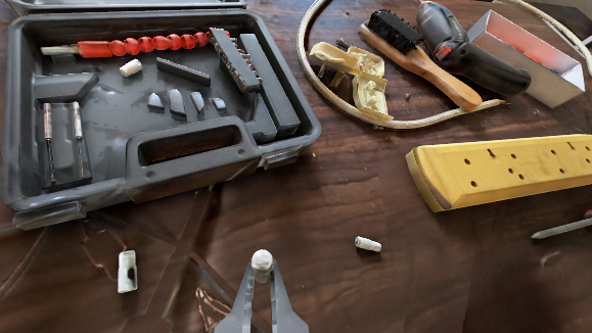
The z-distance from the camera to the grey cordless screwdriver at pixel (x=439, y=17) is 351 millimeters.
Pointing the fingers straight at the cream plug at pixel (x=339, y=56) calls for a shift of 79 millimeters right and 71 millimeters up.
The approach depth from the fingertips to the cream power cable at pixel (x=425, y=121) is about 181 millimeters.
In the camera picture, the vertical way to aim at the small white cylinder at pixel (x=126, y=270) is down.
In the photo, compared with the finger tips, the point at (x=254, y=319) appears lower.
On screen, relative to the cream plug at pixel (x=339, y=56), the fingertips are lower.
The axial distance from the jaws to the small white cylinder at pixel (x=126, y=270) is 15 millimeters.
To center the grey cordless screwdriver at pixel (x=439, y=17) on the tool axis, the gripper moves 244 millimeters right and 108 millimeters up.
